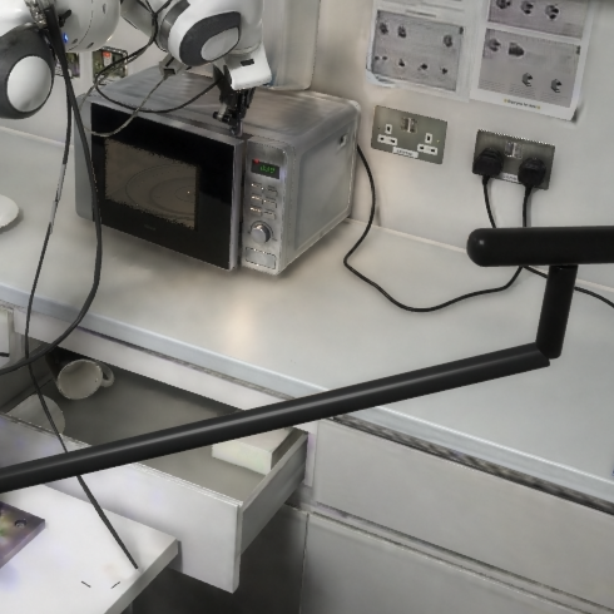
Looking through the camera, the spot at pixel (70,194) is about 2.35 metres away.
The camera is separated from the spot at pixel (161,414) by 2.05 metres.
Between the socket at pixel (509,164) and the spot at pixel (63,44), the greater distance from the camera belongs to the socket at pixel (509,164).
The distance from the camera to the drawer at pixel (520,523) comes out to 1.74 metres.
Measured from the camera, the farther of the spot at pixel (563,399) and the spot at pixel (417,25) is the spot at pixel (417,25).
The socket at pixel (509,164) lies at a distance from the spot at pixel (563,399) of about 0.51 metres.
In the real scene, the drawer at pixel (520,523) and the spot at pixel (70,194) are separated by 1.13 metres, point to point.
